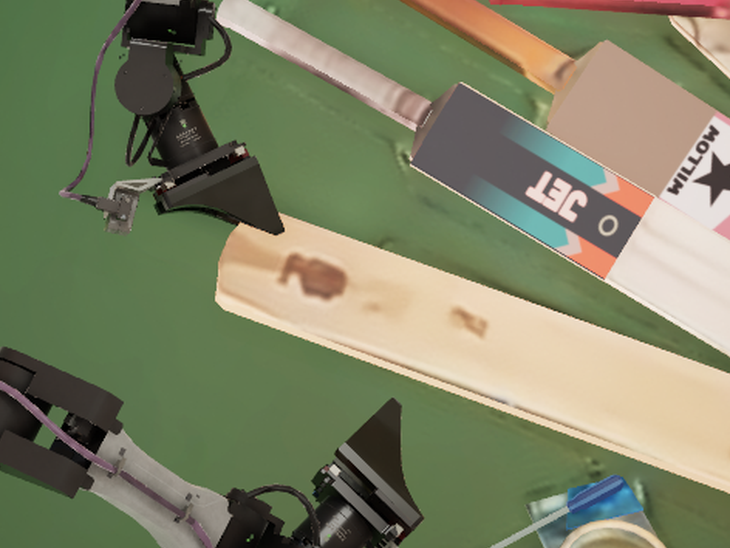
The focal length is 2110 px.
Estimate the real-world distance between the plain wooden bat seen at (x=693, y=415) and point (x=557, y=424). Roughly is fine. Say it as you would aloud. thirteen centimetres
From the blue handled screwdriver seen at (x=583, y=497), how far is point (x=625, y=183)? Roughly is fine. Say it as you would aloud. thirty-two centimetres
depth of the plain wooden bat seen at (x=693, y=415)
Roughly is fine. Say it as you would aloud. two hundred five centimetres
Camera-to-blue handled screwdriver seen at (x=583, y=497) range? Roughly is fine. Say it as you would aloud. two hundred four centimetres
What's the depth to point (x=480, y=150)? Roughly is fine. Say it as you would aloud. two hundred thirteen centimetres
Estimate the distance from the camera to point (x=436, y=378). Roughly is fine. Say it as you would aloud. two hundred six centimetres
